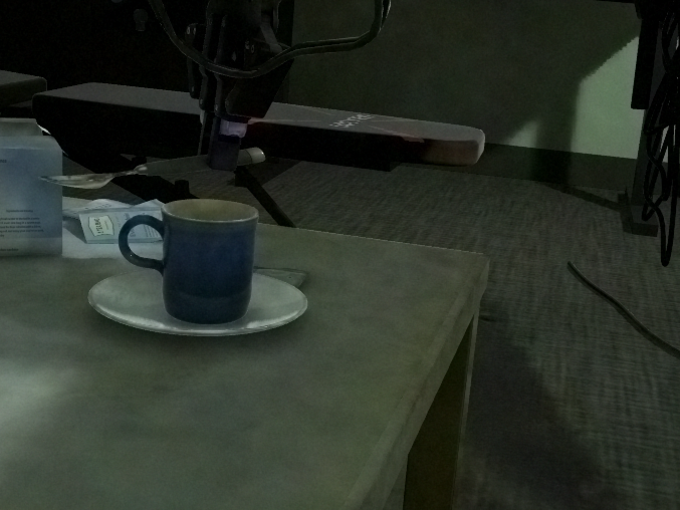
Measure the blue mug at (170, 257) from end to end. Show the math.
Physical size ≈ 8.2 cm
Edges: (121, 253), (252, 266)
Apparent size = √((252 - 121)² + (266 - 253)²) = 132 px
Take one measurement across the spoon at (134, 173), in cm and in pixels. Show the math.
Physical size ≈ 10.6 cm
Edges: (58, 183), (205, 164)
Apparent size = √((205 - 58)² + (183 - 164)²) = 148 px
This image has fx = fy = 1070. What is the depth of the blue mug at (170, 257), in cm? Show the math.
Distance = focal length × physical size / apparent size = 1070 × 8.2 / 132 = 66.5 cm
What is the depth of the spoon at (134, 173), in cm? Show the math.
Distance = focal length × physical size / apparent size = 1070 × 10.6 / 148 = 76.6 cm
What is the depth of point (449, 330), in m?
0.72
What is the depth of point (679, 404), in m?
1.82
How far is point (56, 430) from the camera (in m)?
0.52
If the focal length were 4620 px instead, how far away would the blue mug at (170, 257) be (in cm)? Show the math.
Distance = focal length × physical size / apparent size = 4620 × 8.2 / 132 = 287.0 cm
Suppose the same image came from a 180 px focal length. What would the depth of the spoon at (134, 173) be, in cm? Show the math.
Distance = focal length × physical size / apparent size = 180 × 10.6 / 148 = 12.9 cm
